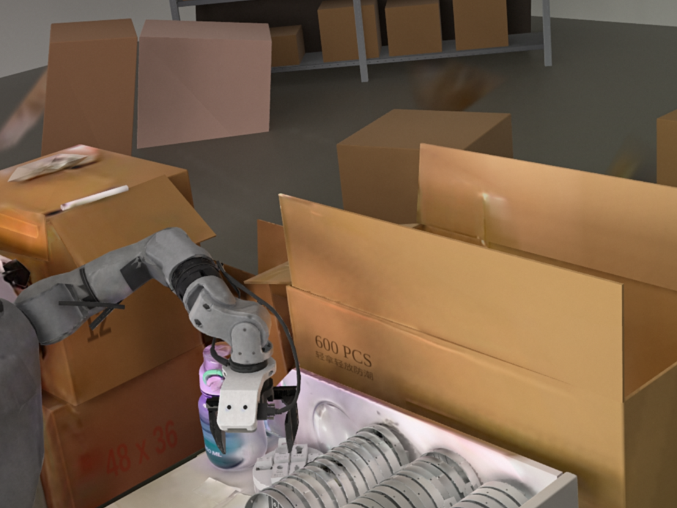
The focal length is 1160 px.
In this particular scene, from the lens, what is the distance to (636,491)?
1387 mm

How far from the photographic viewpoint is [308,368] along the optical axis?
1.77 metres

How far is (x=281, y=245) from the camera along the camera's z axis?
2875 mm

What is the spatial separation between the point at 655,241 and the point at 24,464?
0.91 meters

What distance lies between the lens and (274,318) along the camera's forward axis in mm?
2475

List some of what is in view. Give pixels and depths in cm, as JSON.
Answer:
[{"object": "grey round housing", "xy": [384, 465], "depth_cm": 146.7}]

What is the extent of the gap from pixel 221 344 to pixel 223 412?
251mm

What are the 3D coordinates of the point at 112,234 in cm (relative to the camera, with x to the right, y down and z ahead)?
(-44.5, -3.8, 227.9)

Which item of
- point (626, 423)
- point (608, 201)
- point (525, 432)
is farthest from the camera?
point (608, 201)

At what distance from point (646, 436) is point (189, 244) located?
24.51 inches

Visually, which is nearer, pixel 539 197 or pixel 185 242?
pixel 185 242

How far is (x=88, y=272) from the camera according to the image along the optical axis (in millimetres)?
1547

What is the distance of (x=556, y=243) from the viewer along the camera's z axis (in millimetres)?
1714

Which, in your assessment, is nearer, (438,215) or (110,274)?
(110,274)

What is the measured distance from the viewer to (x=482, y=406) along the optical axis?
4.931 feet

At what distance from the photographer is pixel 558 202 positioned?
5.527 ft

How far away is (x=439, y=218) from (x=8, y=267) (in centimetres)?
84.2

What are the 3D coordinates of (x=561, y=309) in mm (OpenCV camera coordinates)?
(259, 64, 1347)
